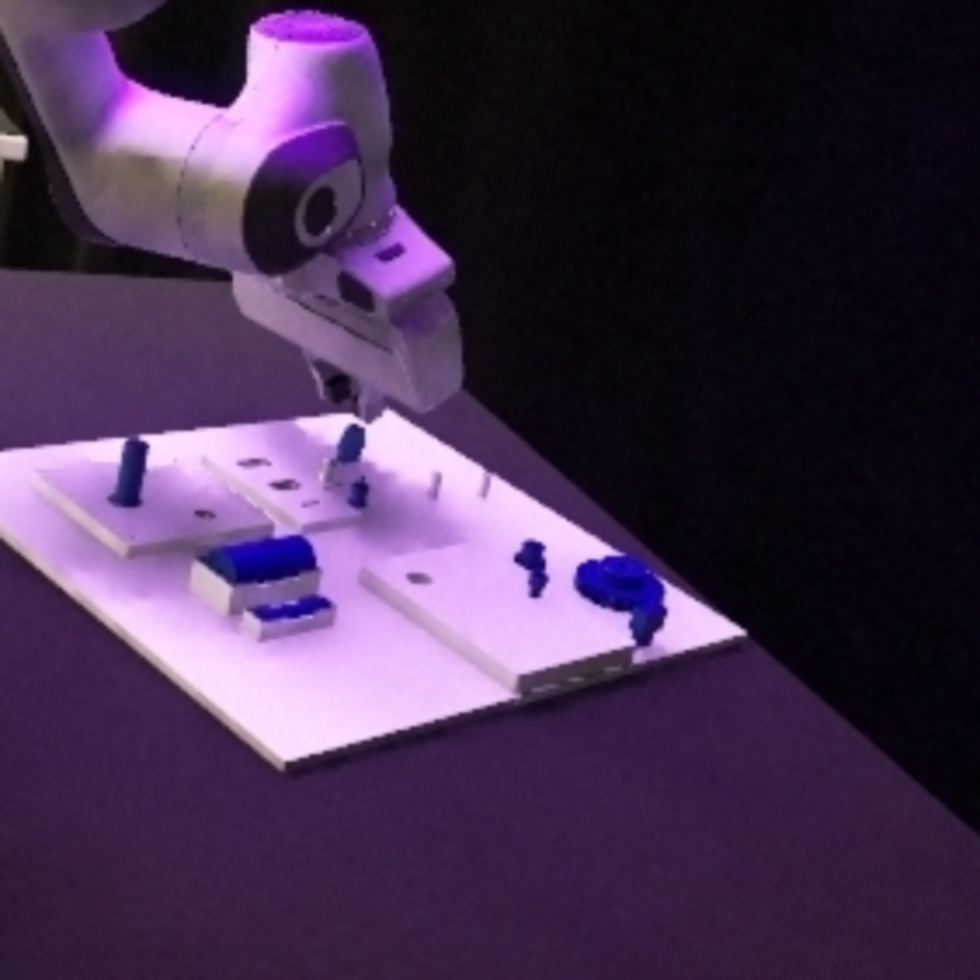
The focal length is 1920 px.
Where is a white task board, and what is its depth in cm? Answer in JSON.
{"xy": [377, 668], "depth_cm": 111.1}
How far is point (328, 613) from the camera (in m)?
1.14
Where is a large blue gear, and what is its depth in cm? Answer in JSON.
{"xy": [641, 585], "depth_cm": 128.2}
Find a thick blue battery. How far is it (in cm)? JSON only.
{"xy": [231, 564], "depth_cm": 112.4}
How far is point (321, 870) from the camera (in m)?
0.93
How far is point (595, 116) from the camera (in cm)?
209.5
